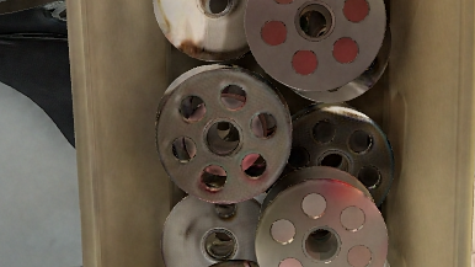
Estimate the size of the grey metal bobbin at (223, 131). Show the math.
True size ≈ 2.6 cm
Edge pixels: (223, 67), (223, 203)
Size in the image = 203 - 67 = 136 px
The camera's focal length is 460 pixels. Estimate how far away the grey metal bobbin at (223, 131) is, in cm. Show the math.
Depth = focal length · true size / size in the image = 460 · 2.6 / 136 = 8.8 cm
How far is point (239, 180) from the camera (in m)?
0.09
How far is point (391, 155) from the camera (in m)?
0.10
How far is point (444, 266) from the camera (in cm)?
7.6
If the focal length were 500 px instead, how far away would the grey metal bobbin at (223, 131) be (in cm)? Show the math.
Depth = focal length · true size / size in the image = 500 · 2.6 / 136 = 9.6 cm
